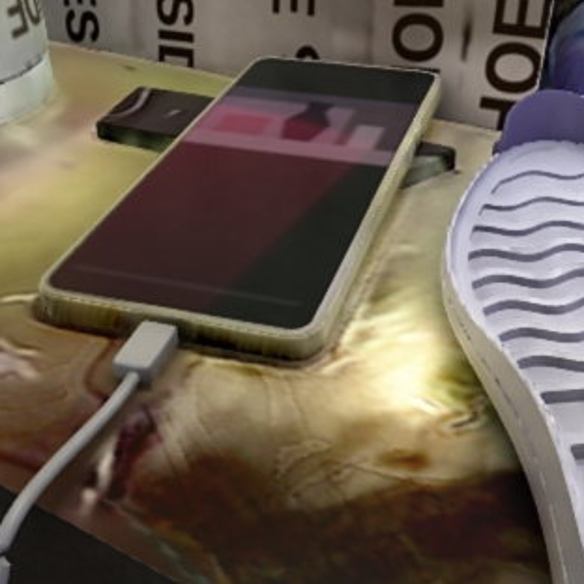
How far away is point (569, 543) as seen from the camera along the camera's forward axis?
144mm

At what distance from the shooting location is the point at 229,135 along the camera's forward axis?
0.297m

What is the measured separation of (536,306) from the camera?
21.8cm

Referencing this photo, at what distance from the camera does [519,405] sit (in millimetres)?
177

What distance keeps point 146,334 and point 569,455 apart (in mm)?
104

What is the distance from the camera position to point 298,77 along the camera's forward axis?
13.16 inches

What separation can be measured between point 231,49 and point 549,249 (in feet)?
0.654

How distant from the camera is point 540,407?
16.5 centimetres

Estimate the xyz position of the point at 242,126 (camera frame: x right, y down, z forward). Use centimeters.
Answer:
(-1.7, -5.8, 30.3)

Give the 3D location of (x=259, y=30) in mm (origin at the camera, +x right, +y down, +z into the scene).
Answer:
(-14, -114, 369)

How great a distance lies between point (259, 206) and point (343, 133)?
53mm

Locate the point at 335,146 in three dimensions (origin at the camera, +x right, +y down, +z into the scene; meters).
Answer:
(0.015, -0.049, 0.287)

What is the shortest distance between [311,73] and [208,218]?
0.108 meters

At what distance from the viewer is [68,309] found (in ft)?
0.760

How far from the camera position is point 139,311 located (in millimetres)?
224

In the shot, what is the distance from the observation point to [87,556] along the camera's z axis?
0.184m
